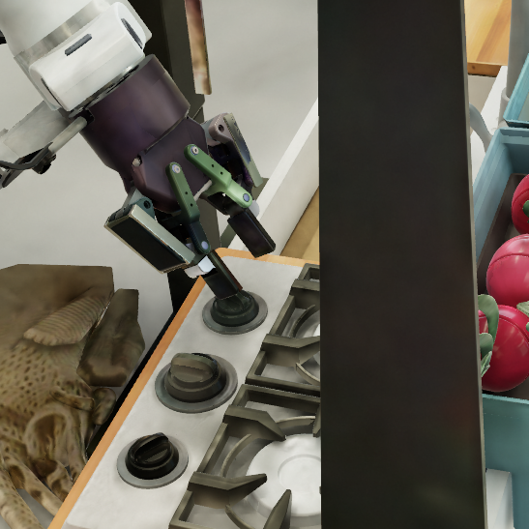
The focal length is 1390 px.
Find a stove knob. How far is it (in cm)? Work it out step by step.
Location: (198, 377)
Opposite edges: (165, 378), (227, 378)
Span in the image = 227 - 165 = 62 px
True span ~ 4.3 cm
Distance = focal length * true span / span in the image = 1390 * 4.3 / 62 = 96.4 cm
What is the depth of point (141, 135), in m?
0.96
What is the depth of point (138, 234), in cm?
96.1
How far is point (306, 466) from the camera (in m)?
0.91
